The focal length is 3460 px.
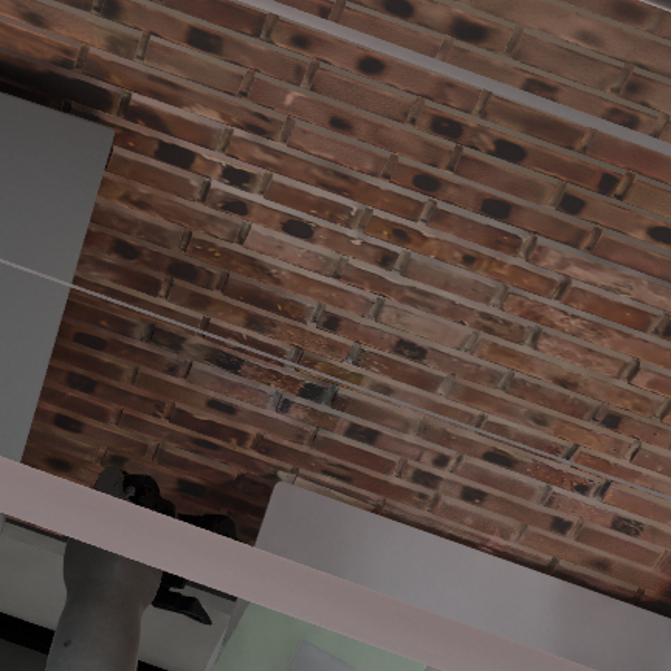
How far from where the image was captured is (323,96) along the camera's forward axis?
389.7 cm

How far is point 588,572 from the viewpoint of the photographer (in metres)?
4.651

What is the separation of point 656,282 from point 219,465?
2.836 ft

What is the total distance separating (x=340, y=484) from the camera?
462.8 centimetres

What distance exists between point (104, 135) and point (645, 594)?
1153mm

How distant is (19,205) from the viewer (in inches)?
151.62

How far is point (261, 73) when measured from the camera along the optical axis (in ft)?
12.772

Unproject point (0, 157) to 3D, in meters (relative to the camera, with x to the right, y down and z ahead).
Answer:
(-0.375, -0.200, 3.875)

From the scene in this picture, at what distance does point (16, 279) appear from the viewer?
3.806 metres

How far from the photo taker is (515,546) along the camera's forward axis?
464.4cm

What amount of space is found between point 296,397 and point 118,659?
1.898 feet

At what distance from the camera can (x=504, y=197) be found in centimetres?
396.4

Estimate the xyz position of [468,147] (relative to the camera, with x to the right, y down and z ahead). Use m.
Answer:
(0.150, -0.211, 3.909)

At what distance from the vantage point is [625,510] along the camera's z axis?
177.09 inches

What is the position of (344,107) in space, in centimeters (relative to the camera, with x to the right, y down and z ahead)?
(1.0, -25.6, 389.8)
